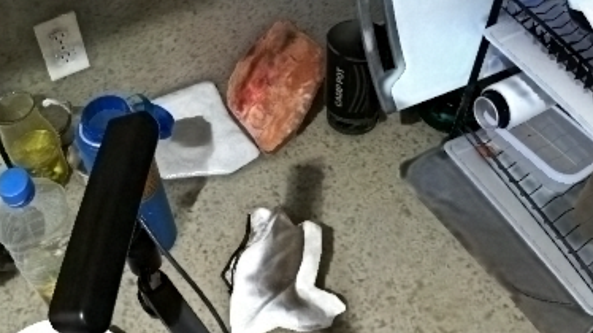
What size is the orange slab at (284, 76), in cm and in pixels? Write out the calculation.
Real span ≈ 19.2 cm
Edges: (243, 125), (315, 41)
Apparent span = √((315 - 243)² + (125 - 41)²) = 111 px
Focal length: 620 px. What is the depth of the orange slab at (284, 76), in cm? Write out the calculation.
Distance = focal length × real span / apparent span = 620 × 19.2 / 111 = 107.2 cm
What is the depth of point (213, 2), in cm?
104.0
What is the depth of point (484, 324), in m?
0.82
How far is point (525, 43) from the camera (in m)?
0.82
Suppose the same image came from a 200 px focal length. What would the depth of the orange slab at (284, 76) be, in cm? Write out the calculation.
Distance = focal length × real span / apparent span = 200 × 19.2 / 111 = 34.6 cm
